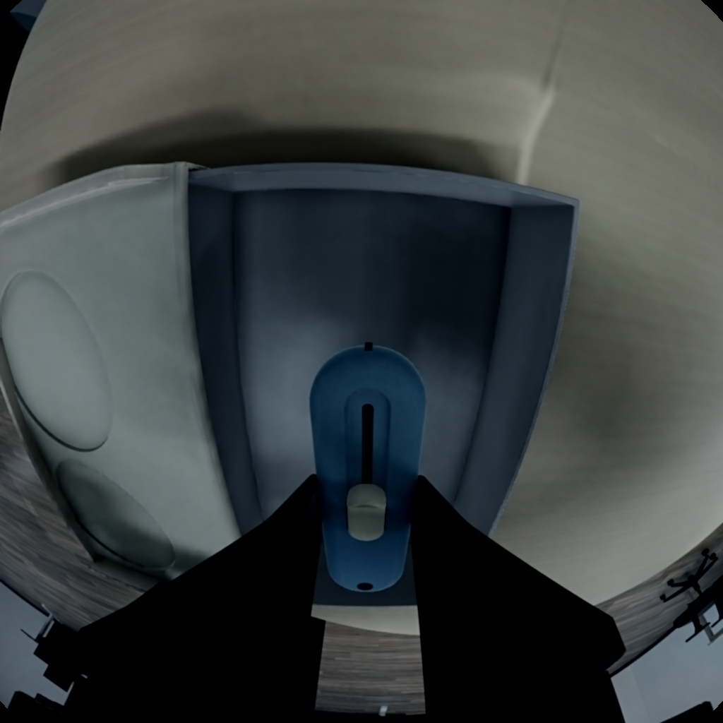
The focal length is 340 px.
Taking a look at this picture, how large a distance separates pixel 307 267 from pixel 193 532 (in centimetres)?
14.6

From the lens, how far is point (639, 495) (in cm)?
22.3

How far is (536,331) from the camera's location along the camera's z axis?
0.125m

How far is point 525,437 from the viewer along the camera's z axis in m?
0.129

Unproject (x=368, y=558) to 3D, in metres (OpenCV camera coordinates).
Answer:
(0.002, 0.069, 0.107)

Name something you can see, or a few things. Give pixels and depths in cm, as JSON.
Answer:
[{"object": "blue utility knife", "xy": [385, 423], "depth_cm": 8.5}]

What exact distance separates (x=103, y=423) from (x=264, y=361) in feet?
0.292

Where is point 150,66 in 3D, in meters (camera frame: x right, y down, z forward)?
(-0.124, -0.173, 0.119)

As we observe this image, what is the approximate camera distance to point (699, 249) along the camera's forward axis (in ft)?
0.464

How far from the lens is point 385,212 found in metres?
0.146

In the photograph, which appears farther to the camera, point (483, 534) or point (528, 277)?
point (528, 277)

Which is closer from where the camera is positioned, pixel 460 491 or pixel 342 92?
pixel 342 92

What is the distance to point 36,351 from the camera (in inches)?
4.46

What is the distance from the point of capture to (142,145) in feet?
0.458

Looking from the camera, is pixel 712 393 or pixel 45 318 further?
pixel 712 393

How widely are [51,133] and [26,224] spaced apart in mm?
131

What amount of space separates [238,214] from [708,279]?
30.6cm

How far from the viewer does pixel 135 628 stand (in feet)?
0.096
